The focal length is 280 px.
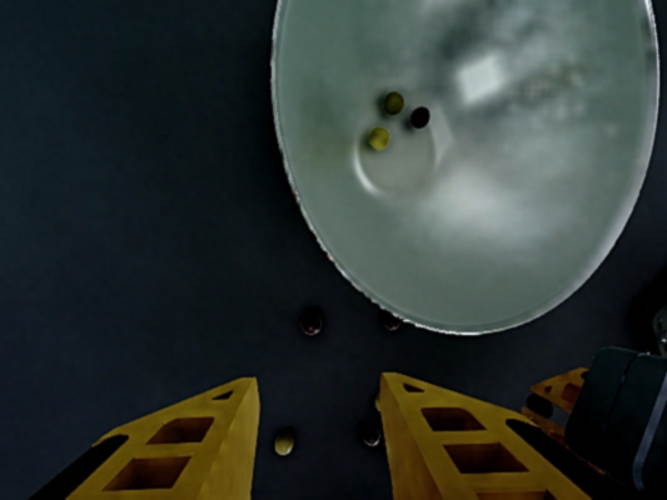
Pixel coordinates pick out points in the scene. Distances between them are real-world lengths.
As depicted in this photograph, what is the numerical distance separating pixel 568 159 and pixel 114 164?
285 millimetres

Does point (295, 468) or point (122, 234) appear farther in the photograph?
point (295, 468)

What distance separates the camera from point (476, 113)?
216mm

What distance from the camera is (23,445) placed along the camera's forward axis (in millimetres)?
162

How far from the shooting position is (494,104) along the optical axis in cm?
21.1

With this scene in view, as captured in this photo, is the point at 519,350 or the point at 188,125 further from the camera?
the point at 519,350

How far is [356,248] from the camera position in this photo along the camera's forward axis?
0.174m

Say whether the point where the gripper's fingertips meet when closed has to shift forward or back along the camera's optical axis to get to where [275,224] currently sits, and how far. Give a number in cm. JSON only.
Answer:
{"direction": "forward", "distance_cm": 10.7}

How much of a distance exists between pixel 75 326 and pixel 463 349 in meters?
0.297

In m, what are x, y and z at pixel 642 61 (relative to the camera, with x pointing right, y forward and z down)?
(0.166, 0.162, -0.101)

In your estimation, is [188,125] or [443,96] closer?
[188,125]

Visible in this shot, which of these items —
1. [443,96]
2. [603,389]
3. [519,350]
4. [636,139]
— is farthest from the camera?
[519,350]

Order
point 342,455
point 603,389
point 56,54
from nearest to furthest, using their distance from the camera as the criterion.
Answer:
point 603,389 < point 56,54 < point 342,455

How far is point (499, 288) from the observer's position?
17.8 cm

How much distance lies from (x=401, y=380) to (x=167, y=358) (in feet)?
0.557

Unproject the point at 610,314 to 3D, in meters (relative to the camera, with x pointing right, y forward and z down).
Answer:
(0.304, 0.330, 0.072)

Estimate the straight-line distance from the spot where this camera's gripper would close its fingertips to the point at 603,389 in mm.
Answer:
98

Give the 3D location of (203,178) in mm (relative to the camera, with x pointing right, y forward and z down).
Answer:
(-83, 176, -46)

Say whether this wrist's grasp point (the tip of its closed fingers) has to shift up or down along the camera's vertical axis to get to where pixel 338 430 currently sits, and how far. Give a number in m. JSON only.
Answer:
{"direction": "down", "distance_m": 0.108}

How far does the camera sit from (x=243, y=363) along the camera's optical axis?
201 mm

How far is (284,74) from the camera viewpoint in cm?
12.6

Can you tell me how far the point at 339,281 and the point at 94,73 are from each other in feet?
0.640

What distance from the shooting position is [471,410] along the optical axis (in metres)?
0.064

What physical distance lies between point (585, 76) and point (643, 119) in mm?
41

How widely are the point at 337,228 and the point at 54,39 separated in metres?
0.181

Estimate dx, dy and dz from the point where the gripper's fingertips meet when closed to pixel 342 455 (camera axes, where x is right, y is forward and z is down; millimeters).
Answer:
(11, 152, 131)

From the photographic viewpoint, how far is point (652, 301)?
1.086 ft
